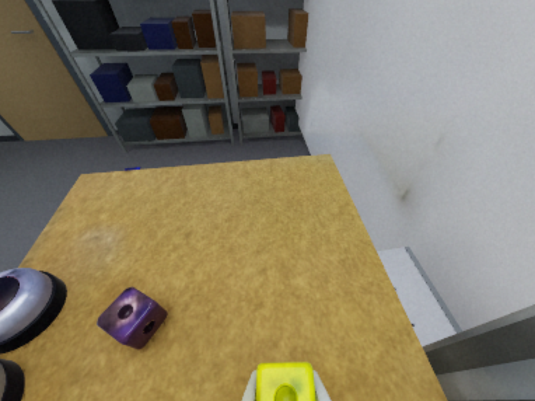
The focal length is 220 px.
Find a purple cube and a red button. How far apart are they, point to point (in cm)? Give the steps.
Purple cube: pixel (122, 318), depth ≈ 18.6 cm
Red button: pixel (44, 304), depth ≈ 20.2 cm
Offset in the image plane ≈ 8.4 cm
Depth offset = 20.2 - 18.6 = 1.6 cm
Total distance = √(offset in the image plane² + depth offset²) = √(8.4² + 1.6²) = 8.6 cm
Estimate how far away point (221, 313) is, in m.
0.216
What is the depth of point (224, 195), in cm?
32.5
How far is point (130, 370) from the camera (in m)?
0.185
